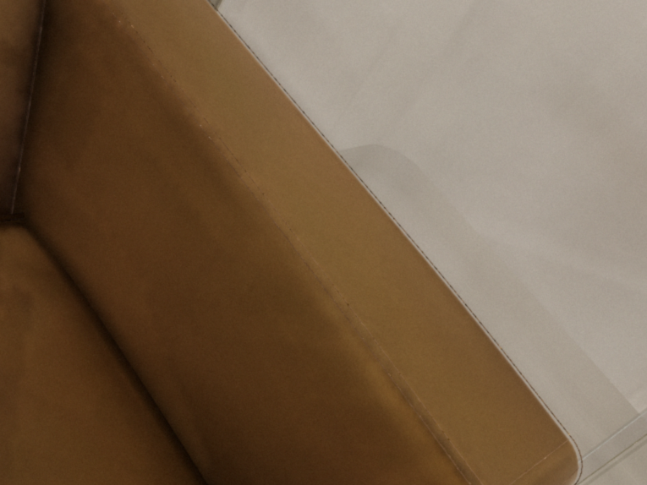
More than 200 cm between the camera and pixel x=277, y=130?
nope
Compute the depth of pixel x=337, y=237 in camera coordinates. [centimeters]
60.2 cm
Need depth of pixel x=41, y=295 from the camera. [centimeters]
76.0 cm
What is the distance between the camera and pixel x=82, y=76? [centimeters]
71.1 cm
